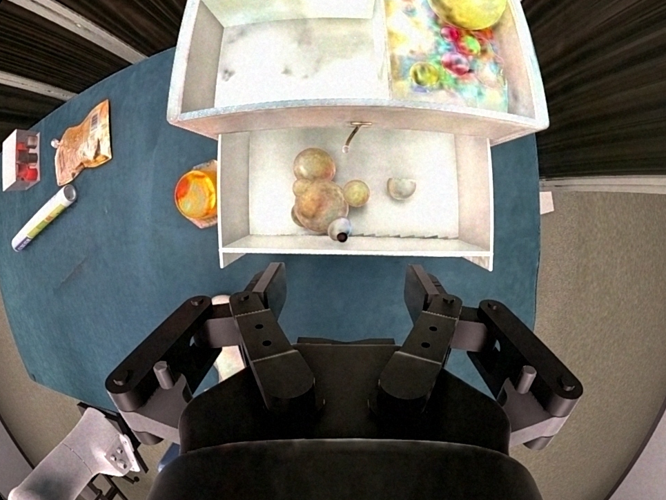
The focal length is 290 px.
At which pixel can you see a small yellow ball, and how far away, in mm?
(418,71), 133 mm

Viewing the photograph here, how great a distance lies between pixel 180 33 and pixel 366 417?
0.651 feet

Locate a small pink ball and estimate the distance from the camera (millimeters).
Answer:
(458,65), 130 millimeters

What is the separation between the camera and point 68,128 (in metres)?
0.368

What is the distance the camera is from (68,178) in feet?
1.263

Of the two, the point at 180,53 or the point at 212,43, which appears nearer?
the point at 180,53

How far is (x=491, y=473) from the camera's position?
23 mm

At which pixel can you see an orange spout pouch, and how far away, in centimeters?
(90, 137), 35.6 centimeters

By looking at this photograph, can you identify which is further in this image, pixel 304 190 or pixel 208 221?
pixel 208 221

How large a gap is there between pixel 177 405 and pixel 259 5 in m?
0.210

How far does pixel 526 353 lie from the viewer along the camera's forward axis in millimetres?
72

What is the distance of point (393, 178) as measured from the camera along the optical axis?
0.217 m

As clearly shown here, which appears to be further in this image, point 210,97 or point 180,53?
point 210,97

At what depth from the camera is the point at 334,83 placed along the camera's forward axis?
0.162m

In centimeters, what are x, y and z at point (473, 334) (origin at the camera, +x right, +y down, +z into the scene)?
(5.5, 3.3, 10.2)

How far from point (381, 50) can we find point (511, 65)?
0.084 meters

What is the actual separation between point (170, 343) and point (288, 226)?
0.577 ft

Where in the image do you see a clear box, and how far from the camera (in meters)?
(25,170), 0.351 meters

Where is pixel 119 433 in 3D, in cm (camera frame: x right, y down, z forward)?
(-53.1, 45.0, 47.3)

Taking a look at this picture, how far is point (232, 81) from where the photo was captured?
0.164 meters

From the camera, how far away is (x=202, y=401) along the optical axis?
0.060 m
